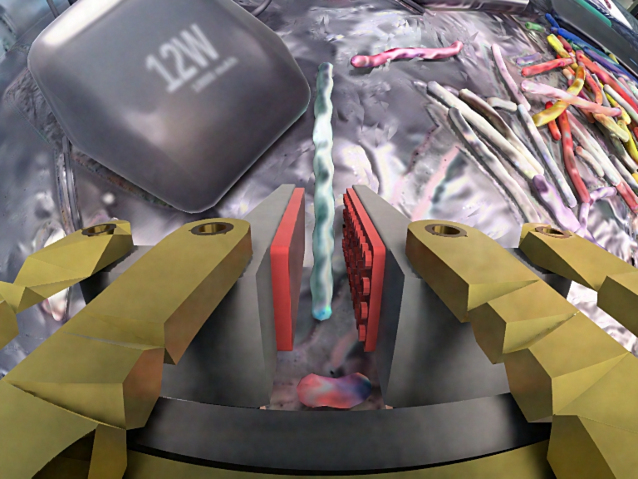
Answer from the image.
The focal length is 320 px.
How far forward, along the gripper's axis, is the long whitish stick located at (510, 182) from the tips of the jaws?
Approx. 2.2 centimeters.
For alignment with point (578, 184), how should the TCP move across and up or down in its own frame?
The sideways and vertical offset from the gripper's axis to point (578, 184) is 12.8 centimeters right and 1.5 centimeters up.
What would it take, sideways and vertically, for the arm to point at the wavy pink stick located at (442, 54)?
Correction is 6.4 centimeters right and 7.5 centimeters up.
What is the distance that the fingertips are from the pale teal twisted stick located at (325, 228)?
I estimate 0.8 centimeters.
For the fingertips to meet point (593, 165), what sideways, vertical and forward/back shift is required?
About 15.1 centimeters right, 2.5 centimeters up and 3.4 centimeters forward.
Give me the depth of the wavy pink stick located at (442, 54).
14.2 centimeters or so.
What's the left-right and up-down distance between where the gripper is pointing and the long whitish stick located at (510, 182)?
It needs 8.2 centimeters right and 1.2 centimeters up.
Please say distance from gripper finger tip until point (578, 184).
It's 13.1 centimeters.
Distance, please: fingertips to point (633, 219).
About 18.7 centimeters from point (633, 219).
